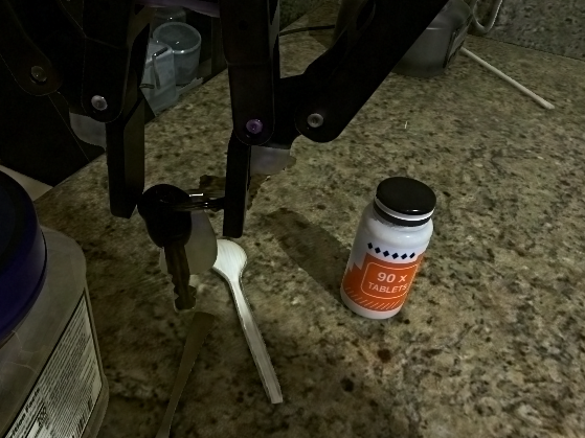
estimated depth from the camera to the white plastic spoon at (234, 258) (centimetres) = 43.2
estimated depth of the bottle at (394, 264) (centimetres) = 38.0
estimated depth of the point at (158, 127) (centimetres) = 60.6
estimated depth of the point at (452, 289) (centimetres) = 45.9
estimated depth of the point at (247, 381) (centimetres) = 35.7
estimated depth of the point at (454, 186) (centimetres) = 58.5
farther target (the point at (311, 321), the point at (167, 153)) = point at (167, 153)
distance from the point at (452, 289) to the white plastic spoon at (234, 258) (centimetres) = 18.5
